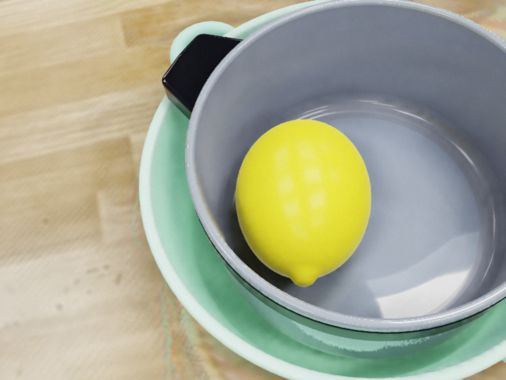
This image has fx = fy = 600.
The range from the camera to the yellow lemon is 7.8 inches.
The yellow lemon measures 2.0 inches across.
